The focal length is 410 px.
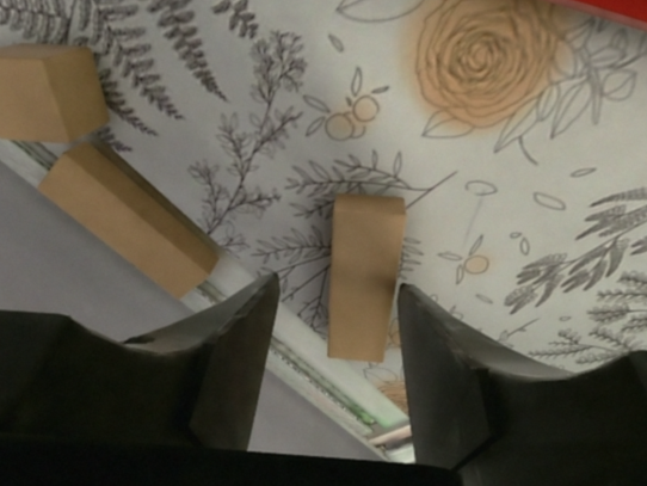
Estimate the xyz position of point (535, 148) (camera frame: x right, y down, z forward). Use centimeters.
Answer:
(7.1, -3.1, 13.6)

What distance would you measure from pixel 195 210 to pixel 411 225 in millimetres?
86

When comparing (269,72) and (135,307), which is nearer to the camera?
(269,72)

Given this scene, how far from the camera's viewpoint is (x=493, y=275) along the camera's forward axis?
165mm

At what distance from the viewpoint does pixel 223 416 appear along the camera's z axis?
0.091m

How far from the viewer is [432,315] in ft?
0.359

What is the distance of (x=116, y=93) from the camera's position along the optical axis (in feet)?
0.465

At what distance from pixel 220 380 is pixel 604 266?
15.1 centimetres

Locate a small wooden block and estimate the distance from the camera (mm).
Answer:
[72,104], 126 mm

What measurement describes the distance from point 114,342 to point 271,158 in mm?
108

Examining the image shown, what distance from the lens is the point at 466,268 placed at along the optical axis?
0.164m

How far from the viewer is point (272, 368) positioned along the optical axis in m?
0.284

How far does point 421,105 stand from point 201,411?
11.0 centimetres

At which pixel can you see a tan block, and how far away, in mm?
(359, 240), 145 mm

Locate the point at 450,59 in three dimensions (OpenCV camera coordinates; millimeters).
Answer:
(39, -56, 125)

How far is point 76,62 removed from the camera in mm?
127

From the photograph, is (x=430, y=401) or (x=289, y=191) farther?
(x=289, y=191)

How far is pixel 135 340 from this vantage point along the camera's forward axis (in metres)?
0.081

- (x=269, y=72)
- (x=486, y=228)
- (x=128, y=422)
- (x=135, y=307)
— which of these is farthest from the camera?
(x=135, y=307)
